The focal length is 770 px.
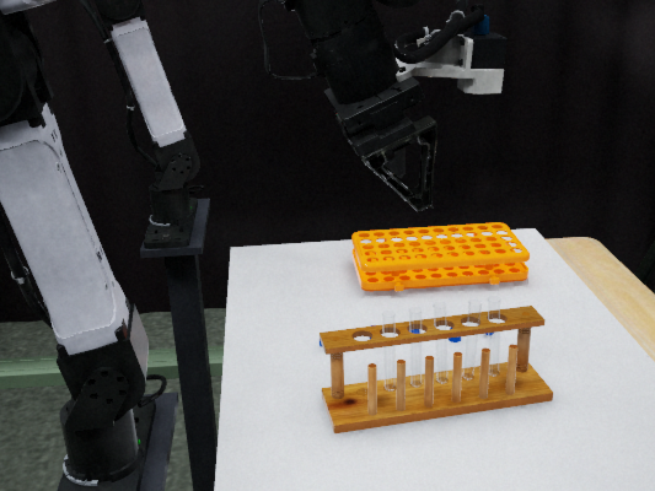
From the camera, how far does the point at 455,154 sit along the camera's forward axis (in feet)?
7.001

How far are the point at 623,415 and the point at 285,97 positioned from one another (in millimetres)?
1444

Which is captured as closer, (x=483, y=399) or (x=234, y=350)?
(x=483, y=399)

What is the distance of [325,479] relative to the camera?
72.2 cm

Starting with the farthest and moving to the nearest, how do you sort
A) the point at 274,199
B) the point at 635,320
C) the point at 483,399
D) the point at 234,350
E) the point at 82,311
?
the point at 274,199
the point at 635,320
the point at 234,350
the point at 483,399
the point at 82,311

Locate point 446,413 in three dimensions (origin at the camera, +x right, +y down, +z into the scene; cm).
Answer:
(12.4, 17.4, 80.0)

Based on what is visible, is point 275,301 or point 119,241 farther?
point 119,241

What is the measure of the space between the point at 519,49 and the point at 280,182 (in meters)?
0.729

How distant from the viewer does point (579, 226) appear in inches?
86.17

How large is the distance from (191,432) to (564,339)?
77.0cm

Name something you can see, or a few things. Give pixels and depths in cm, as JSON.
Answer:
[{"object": "orange plastic test tube rack", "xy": [393, 266], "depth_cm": 105.1}, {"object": "wooden test tube rack", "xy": [348, 406], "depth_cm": 80.5}, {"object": "clear test tube", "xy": [388, 362], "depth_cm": 81.1}]

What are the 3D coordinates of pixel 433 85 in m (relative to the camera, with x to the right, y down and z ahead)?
(0.281, -0.426, 2.047)

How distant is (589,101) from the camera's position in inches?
80.56

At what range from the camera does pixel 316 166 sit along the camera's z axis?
7.073 ft

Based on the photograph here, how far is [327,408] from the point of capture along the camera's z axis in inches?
31.83

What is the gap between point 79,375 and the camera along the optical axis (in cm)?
63.8

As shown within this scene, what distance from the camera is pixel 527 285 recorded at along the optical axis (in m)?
1.076

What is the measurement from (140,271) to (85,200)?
257 millimetres
